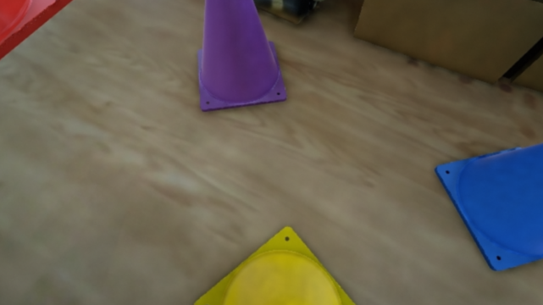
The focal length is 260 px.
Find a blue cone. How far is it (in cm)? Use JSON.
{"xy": [529, 220], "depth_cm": 25.8}
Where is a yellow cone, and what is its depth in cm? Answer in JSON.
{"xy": [265, 298], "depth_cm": 14.2}
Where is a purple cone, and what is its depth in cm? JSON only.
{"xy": [229, 77], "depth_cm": 35.6}
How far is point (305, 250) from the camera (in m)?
0.29
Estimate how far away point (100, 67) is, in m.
0.42
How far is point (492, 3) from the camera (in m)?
0.33
